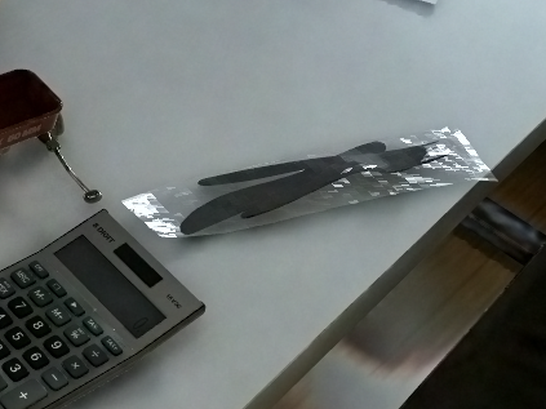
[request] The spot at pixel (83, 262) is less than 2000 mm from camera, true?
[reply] Yes
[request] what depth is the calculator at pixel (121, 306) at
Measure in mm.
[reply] 677 mm
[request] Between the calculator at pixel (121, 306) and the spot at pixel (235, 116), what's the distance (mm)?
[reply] 220 mm
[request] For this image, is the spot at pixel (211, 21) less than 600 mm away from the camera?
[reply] No
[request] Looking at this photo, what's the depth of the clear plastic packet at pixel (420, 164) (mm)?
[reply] 823 mm
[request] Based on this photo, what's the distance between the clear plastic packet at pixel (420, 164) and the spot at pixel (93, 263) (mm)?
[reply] 251 mm
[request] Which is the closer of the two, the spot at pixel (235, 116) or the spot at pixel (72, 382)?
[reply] The spot at pixel (72, 382)
